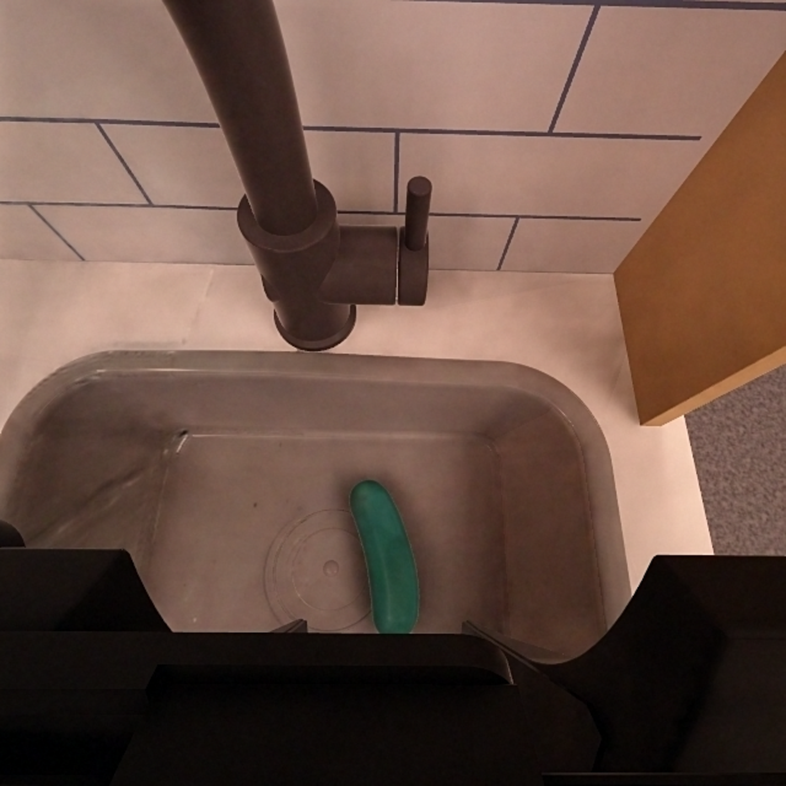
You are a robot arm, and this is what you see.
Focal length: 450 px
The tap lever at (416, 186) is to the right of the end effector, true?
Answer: yep
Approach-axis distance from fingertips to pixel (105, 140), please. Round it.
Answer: 3 inches
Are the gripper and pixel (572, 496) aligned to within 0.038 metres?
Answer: nope
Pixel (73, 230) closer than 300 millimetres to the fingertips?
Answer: yep
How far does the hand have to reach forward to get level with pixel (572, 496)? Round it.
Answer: 2 inches
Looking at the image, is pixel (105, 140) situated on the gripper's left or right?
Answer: left
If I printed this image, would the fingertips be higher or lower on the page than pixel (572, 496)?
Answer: lower
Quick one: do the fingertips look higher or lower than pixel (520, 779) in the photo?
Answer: higher
